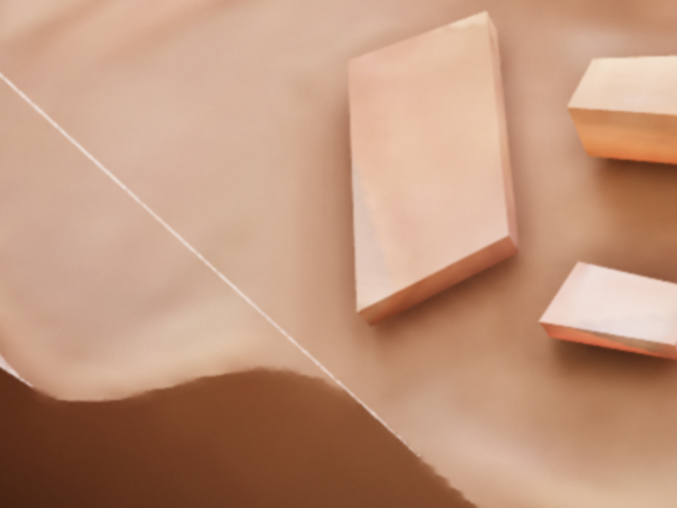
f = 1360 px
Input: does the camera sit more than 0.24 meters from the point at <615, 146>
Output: no
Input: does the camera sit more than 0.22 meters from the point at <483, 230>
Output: no
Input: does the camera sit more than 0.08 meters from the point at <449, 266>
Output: yes
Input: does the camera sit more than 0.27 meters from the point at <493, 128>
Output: no
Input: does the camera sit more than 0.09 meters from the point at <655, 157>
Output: yes
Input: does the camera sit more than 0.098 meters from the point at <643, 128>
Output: yes
